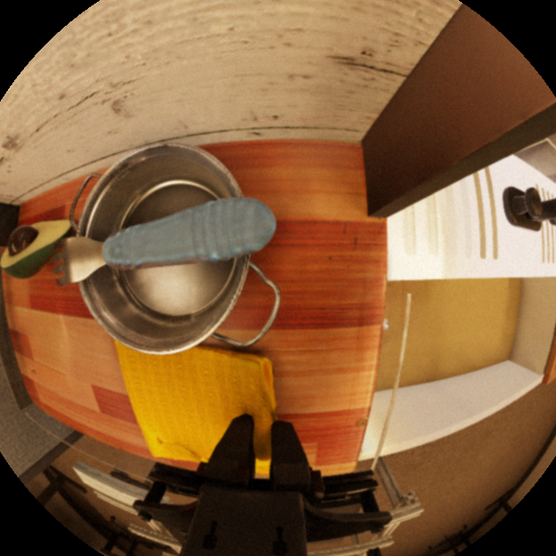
The vector from point x=236, y=254 to the blue handled fork at pixel x=173, y=244 has a length of 3 cm.
The depth at point x=360, y=221 is 12 cm.
Point x=62, y=357 and point x=360, y=221 sit about 26 cm from each other.
Seen from the camera, point x=279, y=399 lies at a depth of 13 cm.
Along the camera's viewing axis, the blue handled fork at pixel x=173, y=244 is 8 cm out.
Comparing point x=256, y=189 and point x=236, y=254, the smaller distance from the camera belongs to point x=236, y=254.
Point x=62, y=357 has a depth from the camera of 13 cm.
